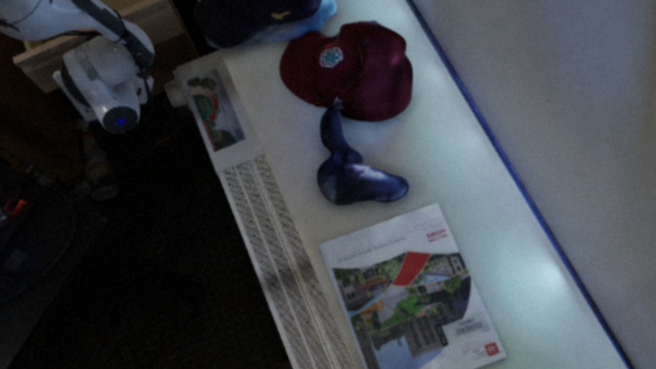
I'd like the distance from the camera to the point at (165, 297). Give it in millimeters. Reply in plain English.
Looks like 1690 mm.
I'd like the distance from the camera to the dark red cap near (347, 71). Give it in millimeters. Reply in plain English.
Looks like 1066 mm.
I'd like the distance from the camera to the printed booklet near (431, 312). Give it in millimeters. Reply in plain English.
Looks like 940 mm.
